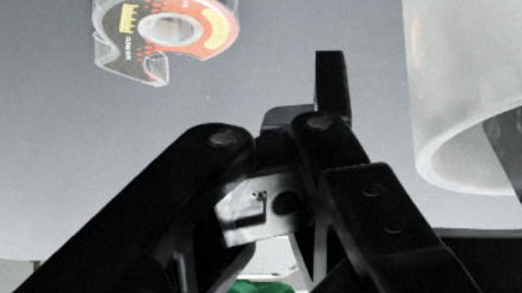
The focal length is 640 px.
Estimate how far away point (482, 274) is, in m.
0.09
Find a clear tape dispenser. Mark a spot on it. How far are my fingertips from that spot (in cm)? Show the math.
Where the fingertips would meet: pixel (411, 86), depth ≈ 16.9 cm
Clear tape dispenser: pixel (200, 18), depth ≈ 29.5 cm
Ahead = object depth - fingertip depth = 29.5 - 16.9 = 12.6 cm
Right of the fingertips ≈ -7.6 cm
Down from the fingertips ≈ -4.3 cm
Straight-line distance = √(ahead² + right² + down²) = √(12.6² + (-7.6)² + (-4.3)²) = 15.3 cm
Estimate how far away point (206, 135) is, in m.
0.12
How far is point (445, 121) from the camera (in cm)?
13.8
